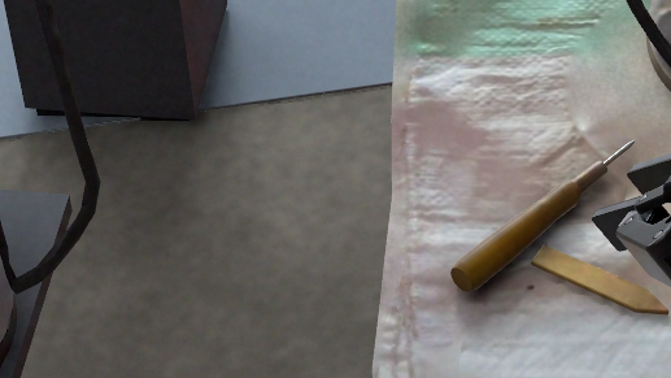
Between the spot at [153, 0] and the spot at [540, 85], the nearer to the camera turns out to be the spot at [540, 85].
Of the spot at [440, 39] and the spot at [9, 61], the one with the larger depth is the spot at [9, 61].
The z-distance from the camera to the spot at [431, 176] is 1.28 metres.
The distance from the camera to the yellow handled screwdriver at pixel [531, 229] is 1.23 metres.
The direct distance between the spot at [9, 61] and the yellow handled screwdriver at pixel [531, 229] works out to 0.78 metres.
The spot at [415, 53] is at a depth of 1.34 metres.
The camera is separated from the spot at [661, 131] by 1.29 metres.
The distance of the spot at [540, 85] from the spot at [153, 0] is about 0.50 metres.
